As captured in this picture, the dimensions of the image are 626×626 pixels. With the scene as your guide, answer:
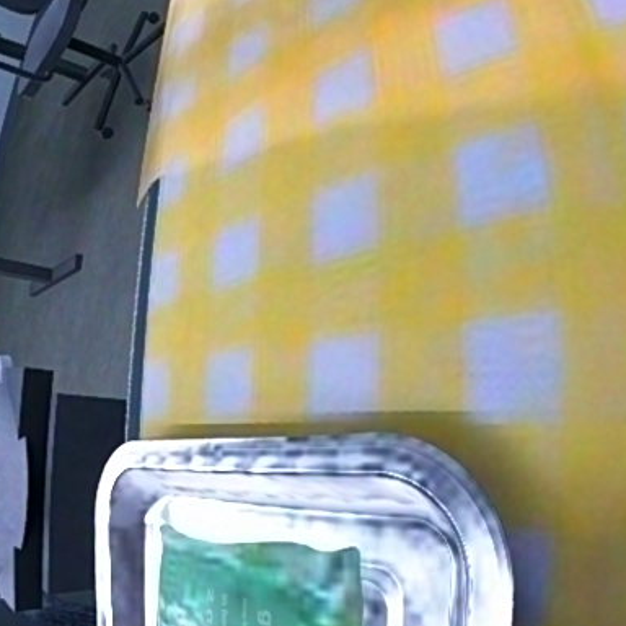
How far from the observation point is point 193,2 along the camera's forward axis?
283mm

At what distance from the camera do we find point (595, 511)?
104 mm

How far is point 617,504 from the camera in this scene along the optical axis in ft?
0.331

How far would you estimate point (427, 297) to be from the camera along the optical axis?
0.481ft

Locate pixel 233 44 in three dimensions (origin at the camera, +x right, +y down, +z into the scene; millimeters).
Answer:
(-35, -136, 240)

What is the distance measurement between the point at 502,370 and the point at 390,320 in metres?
0.038

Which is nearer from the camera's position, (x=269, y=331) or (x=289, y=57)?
(x=269, y=331)

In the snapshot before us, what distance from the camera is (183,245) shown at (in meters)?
0.233

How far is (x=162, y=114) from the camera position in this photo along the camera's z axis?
0.902 feet

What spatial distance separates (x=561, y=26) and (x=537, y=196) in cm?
5.7

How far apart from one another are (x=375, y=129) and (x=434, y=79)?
1.05 inches

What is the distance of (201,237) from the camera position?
225mm

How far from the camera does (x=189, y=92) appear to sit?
0.259m

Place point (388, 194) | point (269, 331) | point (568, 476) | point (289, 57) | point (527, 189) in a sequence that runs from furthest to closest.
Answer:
1. point (289, 57)
2. point (269, 331)
3. point (388, 194)
4. point (527, 189)
5. point (568, 476)

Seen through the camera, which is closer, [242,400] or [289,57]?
[242,400]

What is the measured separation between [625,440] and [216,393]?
14.5cm

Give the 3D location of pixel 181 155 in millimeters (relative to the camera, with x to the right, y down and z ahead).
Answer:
(-63, -80, 251)

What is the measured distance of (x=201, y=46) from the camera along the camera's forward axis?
263mm

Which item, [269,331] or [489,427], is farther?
[269,331]

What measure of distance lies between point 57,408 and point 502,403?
28.4cm

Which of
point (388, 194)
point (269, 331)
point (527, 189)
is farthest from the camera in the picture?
point (269, 331)

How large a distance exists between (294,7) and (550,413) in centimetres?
20.0

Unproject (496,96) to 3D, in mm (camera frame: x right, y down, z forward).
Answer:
(55, -65, 142)
